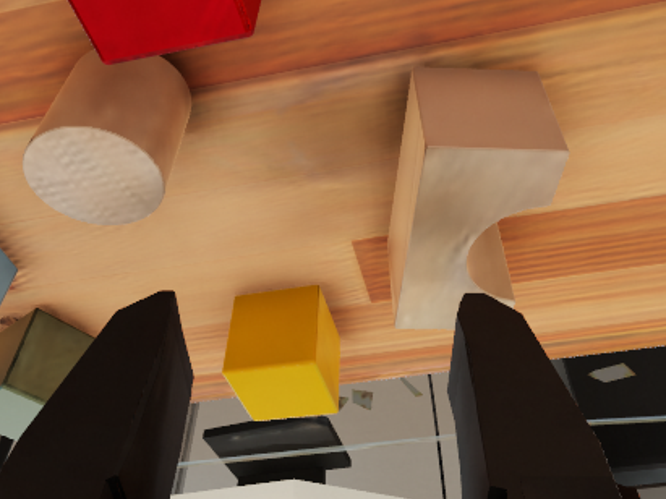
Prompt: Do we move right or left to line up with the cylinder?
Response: Left

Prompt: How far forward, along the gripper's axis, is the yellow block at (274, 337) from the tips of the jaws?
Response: 4.3 cm

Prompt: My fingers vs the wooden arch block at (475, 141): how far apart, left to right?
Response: Right by 3.1 cm

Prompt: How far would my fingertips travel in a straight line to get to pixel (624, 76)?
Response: 9.3 cm

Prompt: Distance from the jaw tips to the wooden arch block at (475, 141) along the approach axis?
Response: 2.3 cm

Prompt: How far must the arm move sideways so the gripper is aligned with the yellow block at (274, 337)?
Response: Left by 1.7 cm

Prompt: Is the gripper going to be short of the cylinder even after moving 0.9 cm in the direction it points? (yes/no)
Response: Yes

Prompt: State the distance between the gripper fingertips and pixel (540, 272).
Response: 9.8 cm

